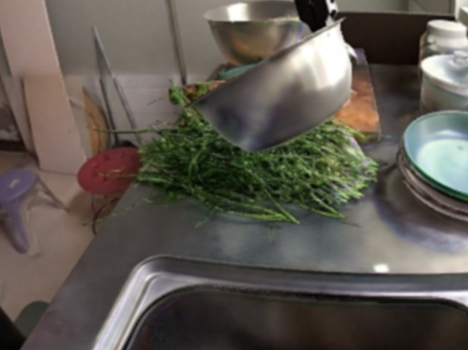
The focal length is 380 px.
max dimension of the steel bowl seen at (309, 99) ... 12.9 centimeters
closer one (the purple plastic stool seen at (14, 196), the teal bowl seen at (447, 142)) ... the teal bowl
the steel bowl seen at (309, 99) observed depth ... 28.3 centimeters
